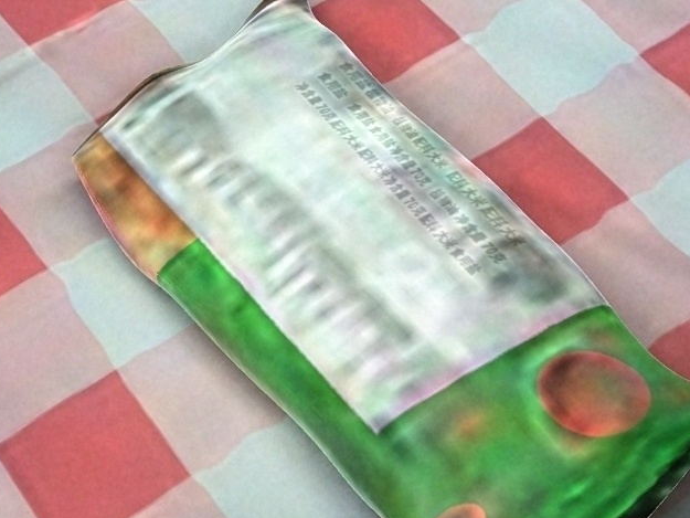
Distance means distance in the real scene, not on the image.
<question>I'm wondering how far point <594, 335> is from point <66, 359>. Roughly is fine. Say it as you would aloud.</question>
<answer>Fifteen centimetres</answer>
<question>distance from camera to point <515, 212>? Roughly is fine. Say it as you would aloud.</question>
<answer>Thirty-six centimetres</answer>
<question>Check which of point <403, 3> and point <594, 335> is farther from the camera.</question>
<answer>Point <403, 3></answer>
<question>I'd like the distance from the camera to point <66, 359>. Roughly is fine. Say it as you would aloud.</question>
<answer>Thirty-eight centimetres</answer>
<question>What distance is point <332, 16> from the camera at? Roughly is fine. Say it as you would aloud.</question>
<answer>Forty-four centimetres</answer>
